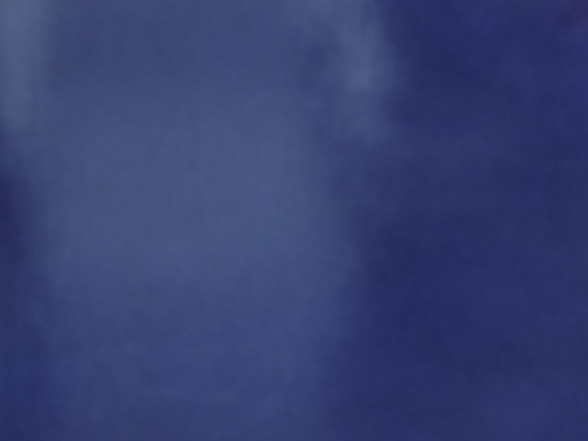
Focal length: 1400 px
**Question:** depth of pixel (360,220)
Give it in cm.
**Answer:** I'd estimate 18.1 cm.

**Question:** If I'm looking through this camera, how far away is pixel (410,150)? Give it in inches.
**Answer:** Around 7.5 in.

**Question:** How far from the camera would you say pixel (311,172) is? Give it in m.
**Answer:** About 0.187 m from the camera.

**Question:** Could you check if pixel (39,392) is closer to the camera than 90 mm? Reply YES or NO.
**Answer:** NO

